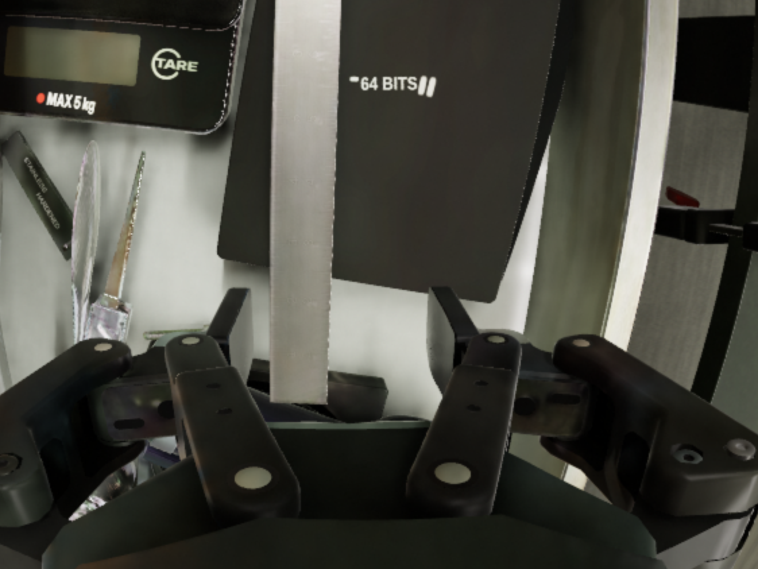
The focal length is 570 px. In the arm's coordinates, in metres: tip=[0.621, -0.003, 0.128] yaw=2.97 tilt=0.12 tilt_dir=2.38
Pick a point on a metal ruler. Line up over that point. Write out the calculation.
Metal ruler: at (309, 244)
Where the gripper would land: (320, 246)
Gap right in the image: about -0.004 m
Gap up in the image: about 0.001 m
Image right, in the arm's axes = (cos(yaw), sin(yaw)) = (cos(2.97), sin(2.97)) = (-0.985, 0.171)
Image up, in the arm's axes = (-sin(yaw), cos(yaw)) = (-0.171, -0.985)
Move = gap right * image right + gap up * image up = -0.004 * (-0.985, 0.171) + 0.001 * (-0.171, -0.985) = (0.004, -0.002) m
New position = tip + move = (0.621, -0.003) + (0.004, -0.002) = (0.625, -0.005) m
Distance to move = sqrt(0.004^2 + (-0.002)^2) = 0.004 m
Lined up before moving (within 0.02 m)? 0.004 < 0.02, so yes
